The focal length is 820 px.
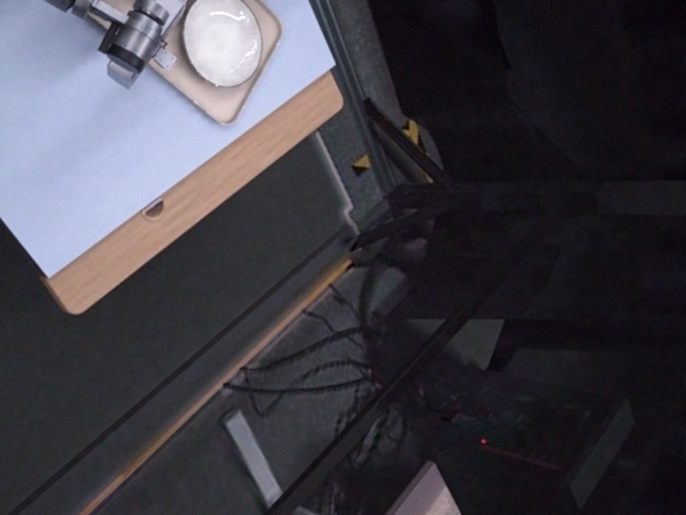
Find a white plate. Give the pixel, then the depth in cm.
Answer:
[232, 49], 161.3 cm

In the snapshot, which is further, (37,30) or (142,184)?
(142,184)

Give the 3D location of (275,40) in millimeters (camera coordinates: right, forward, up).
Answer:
(-139, 1686, 447)

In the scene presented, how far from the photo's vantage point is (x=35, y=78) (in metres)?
1.376

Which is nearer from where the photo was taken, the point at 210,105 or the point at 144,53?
the point at 144,53

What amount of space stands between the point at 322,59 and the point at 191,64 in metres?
0.344

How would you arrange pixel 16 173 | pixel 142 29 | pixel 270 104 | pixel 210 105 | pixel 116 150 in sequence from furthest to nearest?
1. pixel 270 104
2. pixel 210 105
3. pixel 116 150
4. pixel 16 173
5. pixel 142 29

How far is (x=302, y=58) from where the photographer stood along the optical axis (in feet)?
5.763

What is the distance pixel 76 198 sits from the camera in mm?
1437

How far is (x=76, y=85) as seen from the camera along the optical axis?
142.5 cm

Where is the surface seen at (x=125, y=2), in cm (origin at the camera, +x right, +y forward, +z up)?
(-39.0, 146.5, 45.7)

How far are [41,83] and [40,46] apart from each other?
0.200ft

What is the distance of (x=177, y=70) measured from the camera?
5.066ft

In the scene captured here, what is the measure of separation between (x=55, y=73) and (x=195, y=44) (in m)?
0.277

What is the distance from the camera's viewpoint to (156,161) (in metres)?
1.538

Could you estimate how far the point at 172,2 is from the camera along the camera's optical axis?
1.318 meters

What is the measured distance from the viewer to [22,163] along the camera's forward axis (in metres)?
1.371

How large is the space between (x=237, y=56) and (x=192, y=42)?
10.4cm
